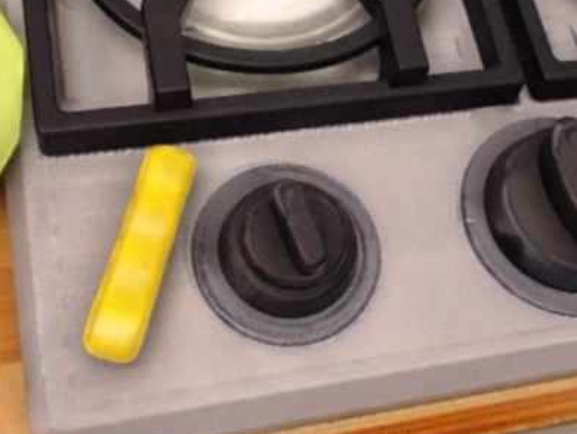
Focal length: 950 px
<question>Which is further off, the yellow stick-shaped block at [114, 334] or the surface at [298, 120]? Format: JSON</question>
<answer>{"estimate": "surface at [298, 120]"}</answer>
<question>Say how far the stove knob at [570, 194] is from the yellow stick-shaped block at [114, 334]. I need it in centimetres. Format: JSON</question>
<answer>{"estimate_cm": 11.8}</answer>
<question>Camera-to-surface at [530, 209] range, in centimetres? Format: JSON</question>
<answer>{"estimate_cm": 24.8}</answer>
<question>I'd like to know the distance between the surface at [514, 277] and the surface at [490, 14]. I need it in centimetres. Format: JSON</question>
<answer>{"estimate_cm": 7.9}</answer>
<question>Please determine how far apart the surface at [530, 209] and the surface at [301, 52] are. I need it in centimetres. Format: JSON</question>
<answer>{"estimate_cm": 7.4}</answer>
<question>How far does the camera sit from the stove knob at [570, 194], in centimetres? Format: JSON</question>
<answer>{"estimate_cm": 24.1}</answer>
